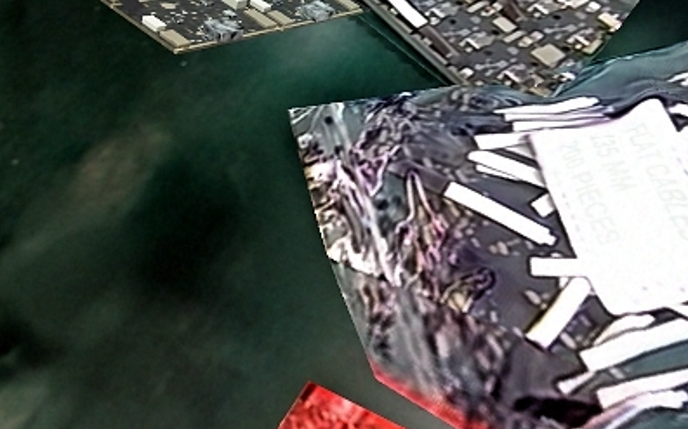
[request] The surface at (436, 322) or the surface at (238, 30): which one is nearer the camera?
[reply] The surface at (238, 30) sits closer.
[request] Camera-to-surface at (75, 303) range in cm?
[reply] Roughly 25.0 centimeters.
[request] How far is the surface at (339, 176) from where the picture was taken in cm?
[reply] Around 26.5 centimeters.
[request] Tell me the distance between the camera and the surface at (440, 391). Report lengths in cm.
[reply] Maybe 23.1 centimeters.
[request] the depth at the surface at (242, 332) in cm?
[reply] Roughly 24.3 centimeters.
